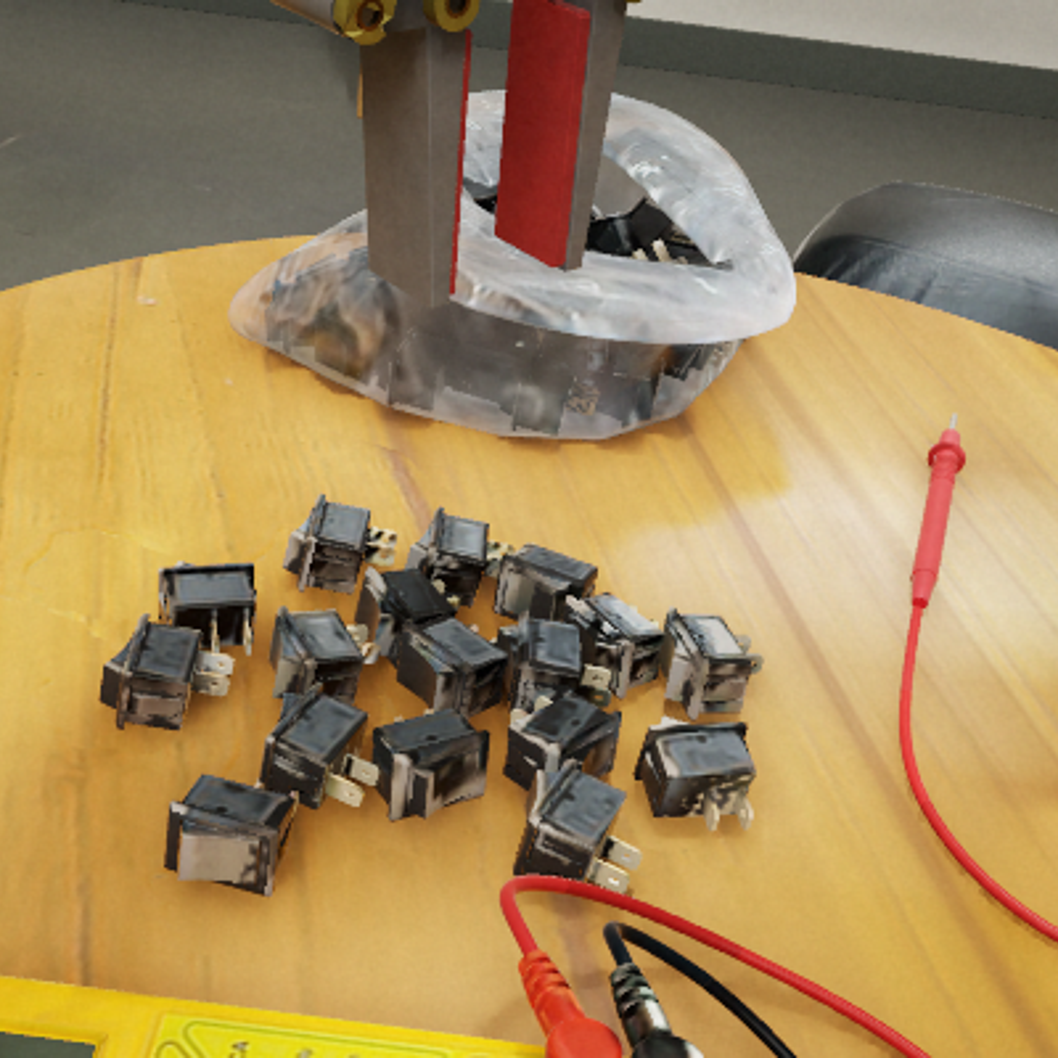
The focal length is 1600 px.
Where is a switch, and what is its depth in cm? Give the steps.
Pixel: (218, 609)
Opposite edges: (159, 606), (256, 609)
Size in the image = √((256 - 159)² + (609 - 606)²) = 97 px
Physical size ≈ 2.1 cm
Depth = focal length × physical size / size in the image = 1600 × 2.1 / 97 = 34.6 cm
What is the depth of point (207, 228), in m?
1.95
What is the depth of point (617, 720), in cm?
32.3
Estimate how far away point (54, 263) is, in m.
1.82
